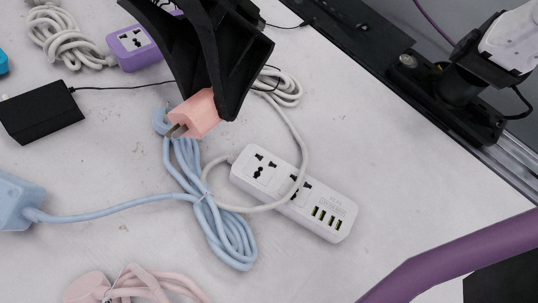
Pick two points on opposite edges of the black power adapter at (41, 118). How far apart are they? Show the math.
Physical size: about 5.3 cm
Edges: (29, 91), (49, 134)
Size in pixels = sqrt((49 - 29)^2 + (134 - 91)^2) = 47 px
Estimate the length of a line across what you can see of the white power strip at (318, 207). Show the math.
Physical size: about 5.6 cm
Edges: (307, 228), (330, 188)
Size in pixels = sqrt((330 - 307)^2 + (228 - 188)^2) = 46 px
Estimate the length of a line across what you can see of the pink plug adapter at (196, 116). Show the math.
Physical size: about 5.1 cm
Edges: (167, 137), (214, 104)
Size in pixels = sqrt((214 - 167)^2 + (137 - 104)^2) = 57 px
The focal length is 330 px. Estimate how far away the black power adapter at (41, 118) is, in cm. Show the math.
Depth = focal length * physical size / size in pixels = 330 * 5.3 / 47 = 37.2 cm
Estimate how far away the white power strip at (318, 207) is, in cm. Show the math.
Depth = focal length * physical size / size in pixels = 330 * 5.6 / 46 = 40.2 cm
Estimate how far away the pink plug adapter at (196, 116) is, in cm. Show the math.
Depth = focal length * physical size / size in pixels = 330 * 5.1 / 57 = 29.5 cm
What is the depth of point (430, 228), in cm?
43.8
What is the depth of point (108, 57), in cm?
44.1
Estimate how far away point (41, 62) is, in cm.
43.4
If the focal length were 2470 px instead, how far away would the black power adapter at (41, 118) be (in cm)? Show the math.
Depth = focal length * physical size / size in pixels = 2470 * 5.3 / 47 = 278.5 cm
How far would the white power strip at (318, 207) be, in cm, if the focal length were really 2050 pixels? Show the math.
Depth = focal length * physical size / size in pixels = 2050 * 5.6 / 46 = 249.6 cm
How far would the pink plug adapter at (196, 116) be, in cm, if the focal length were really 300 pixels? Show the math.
Depth = focal length * physical size / size in pixels = 300 * 5.1 / 57 = 26.8 cm
